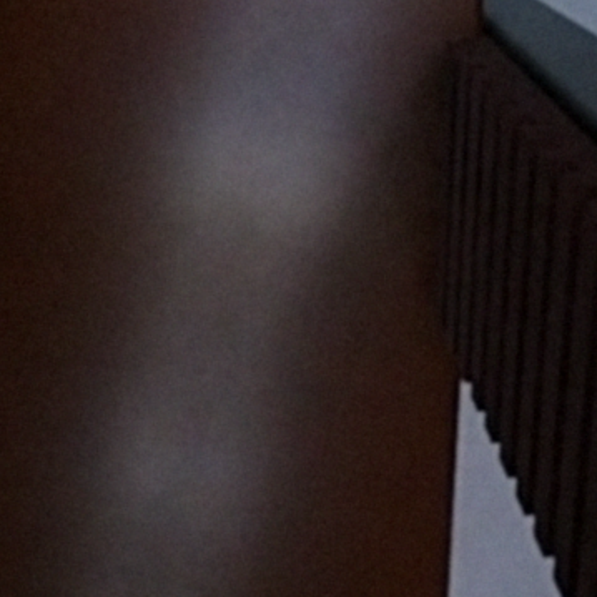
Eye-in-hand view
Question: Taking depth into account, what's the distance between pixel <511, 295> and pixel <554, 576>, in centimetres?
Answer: 1.6 cm.

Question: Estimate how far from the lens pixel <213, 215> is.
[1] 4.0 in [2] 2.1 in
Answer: [1] 4.0 in

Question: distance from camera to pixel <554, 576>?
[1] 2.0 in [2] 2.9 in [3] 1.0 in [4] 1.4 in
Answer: [2] 2.9 in

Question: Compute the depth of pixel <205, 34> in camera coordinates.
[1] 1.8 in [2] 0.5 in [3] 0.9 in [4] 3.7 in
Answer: [4] 3.7 in

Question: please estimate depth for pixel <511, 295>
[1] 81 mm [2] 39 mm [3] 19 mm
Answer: [1] 81 mm

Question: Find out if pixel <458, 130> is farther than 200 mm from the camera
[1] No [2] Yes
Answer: [1] No

